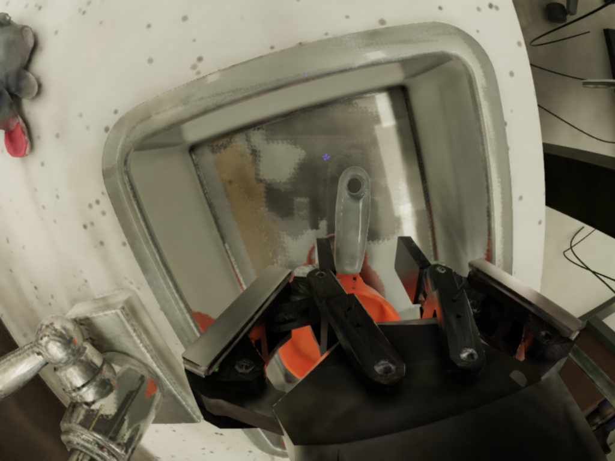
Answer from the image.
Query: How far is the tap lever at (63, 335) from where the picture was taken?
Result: The z-distance from the camera to the tap lever at (63, 335) is 10.0 cm.
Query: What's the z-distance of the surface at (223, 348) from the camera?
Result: The surface at (223, 348) has a depth from the camera of 8.1 cm.
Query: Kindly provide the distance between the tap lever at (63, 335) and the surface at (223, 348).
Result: The estimated distance from the surface at (223, 348) to the tap lever at (63, 335) is 8.7 cm.
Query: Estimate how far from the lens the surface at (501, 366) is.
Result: Seen from the camera, the surface at (501, 366) lies at a depth of 7.7 cm.
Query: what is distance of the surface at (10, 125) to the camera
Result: The surface at (10, 125) has a depth from the camera of 9.8 cm.
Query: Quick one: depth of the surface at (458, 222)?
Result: Relative to the camera, the surface at (458, 222) sits at a depth of 16.6 cm.
